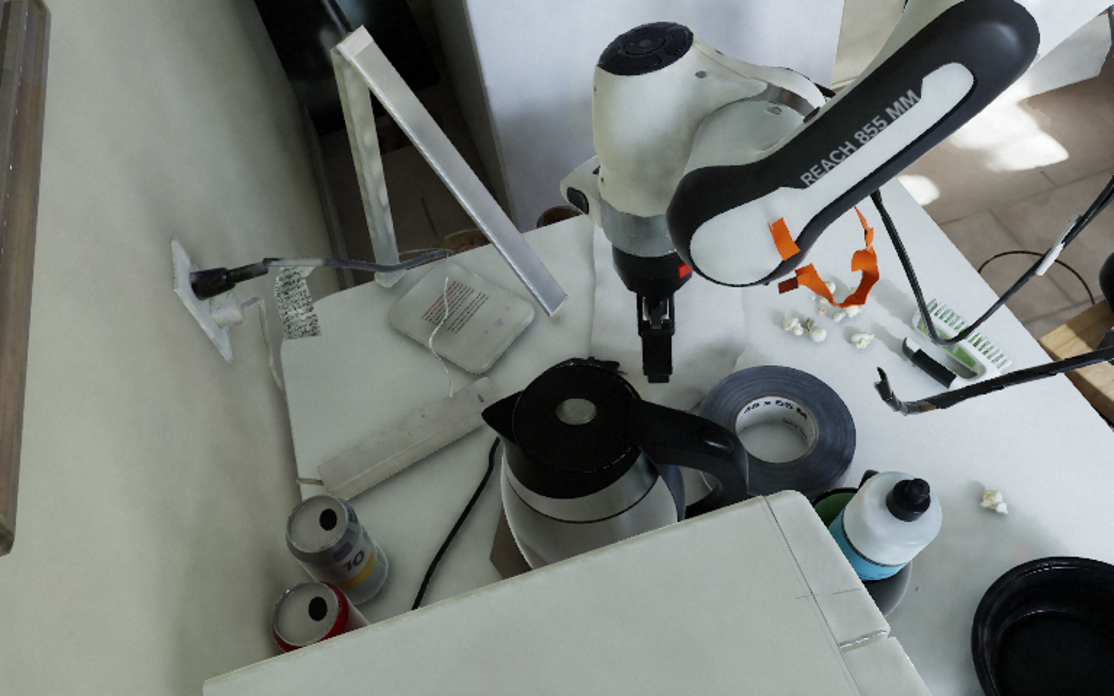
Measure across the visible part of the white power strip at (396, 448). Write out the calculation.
Actual size ≈ 20.5 cm
Opposite edges: (325, 487), (498, 393)
Apparent size = √((498 − 325)² + (487 − 393)²) = 197 px
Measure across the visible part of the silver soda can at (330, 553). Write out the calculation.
Actual size ≈ 6.3 cm
Opposite edges: (308, 573), (363, 525)
Apparent size = √((363 − 308)² + (573 − 525)²) = 73 px
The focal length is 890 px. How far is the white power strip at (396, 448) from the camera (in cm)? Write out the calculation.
Distance = focal length × actual size ÷ apparent size = 890 × 20.5 ÷ 197 = 92.6 cm
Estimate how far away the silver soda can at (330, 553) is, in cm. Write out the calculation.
Distance = focal length × actual size ÷ apparent size = 890 × 6.3 ÷ 73 = 76.8 cm
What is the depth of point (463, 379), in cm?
101.3
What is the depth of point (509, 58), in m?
1.624
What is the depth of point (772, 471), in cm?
84.3
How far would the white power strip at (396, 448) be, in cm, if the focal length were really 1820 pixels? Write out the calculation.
Distance = focal length × actual size ÷ apparent size = 1820 × 20.5 ÷ 197 = 189.4 cm
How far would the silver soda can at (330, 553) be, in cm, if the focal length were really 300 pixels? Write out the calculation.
Distance = focal length × actual size ÷ apparent size = 300 × 6.3 ÷ 73 = 25.9 cm
